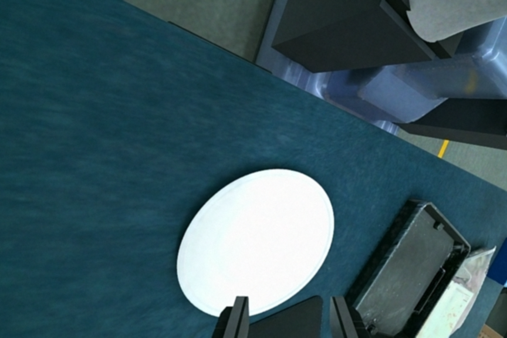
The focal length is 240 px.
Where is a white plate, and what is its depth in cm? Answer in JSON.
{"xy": [281, 230], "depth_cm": 32.6}
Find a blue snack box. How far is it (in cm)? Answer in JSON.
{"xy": [505, 271], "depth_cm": 73.3}
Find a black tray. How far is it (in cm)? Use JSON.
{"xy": [416, 286], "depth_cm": 55.8}
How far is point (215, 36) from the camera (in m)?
0.860
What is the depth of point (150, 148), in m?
0.226
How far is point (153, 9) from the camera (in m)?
0.759
